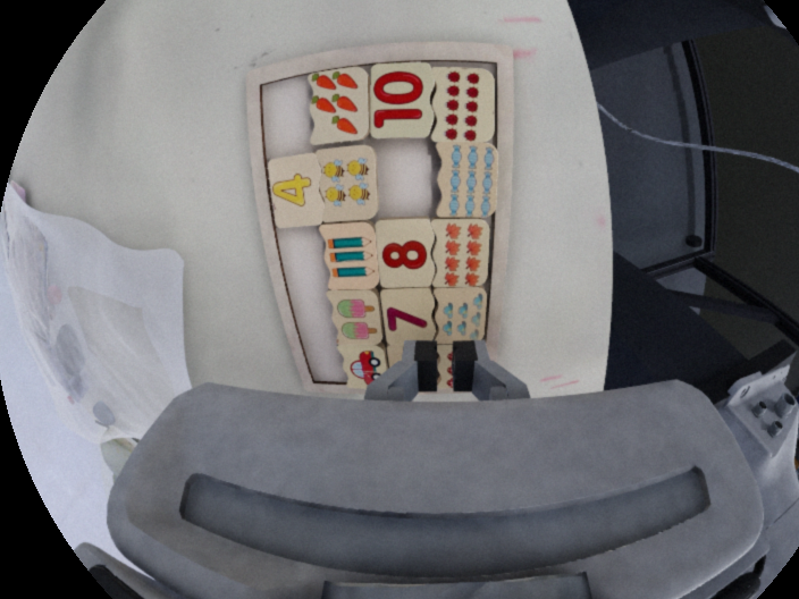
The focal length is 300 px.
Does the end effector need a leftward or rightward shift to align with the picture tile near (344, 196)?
Left.
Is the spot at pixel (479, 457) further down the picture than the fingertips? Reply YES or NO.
YES.
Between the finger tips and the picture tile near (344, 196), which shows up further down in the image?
The finger tips.
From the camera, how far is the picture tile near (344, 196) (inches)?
~5.2 in.
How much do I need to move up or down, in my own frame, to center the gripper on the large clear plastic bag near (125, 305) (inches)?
0.7 in up.
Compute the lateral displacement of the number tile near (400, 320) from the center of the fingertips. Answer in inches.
0.9 in to the left.
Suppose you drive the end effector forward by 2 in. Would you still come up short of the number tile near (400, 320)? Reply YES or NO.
NO.
